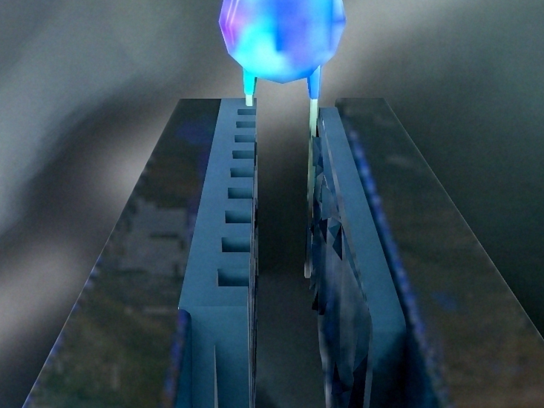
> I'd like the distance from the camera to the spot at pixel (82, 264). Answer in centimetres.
Close to 17.0 centimetres.
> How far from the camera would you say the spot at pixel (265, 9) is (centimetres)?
Approximately 6.2 centimetres.
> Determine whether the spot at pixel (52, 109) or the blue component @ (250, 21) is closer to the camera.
The blue component @ (250, 21) is the nearer one.
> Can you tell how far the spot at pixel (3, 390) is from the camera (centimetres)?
It's roughly 18.9 centimetres from the lens.
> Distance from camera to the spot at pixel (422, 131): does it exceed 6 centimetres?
Yes
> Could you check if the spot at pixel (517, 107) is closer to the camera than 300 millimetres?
Yes
